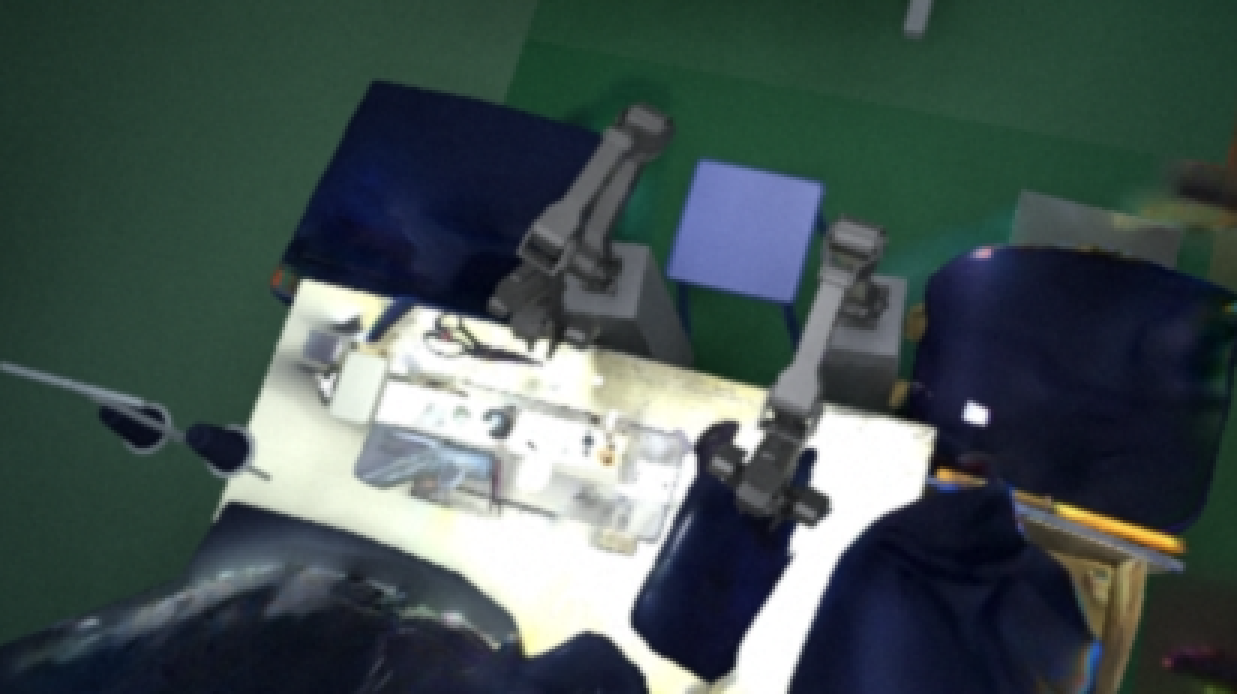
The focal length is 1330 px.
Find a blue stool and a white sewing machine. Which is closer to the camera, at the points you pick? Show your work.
Blue stool: at (767, 211), depth ≈ 266.7 cm
White sewing machine: at (433, 434), depth ≈ 213.2 cm
Comparison: 213.2 < 266.7
Answer: white sewing machine
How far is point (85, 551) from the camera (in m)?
3.135
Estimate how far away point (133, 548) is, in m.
3.119
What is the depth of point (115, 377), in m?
3.266
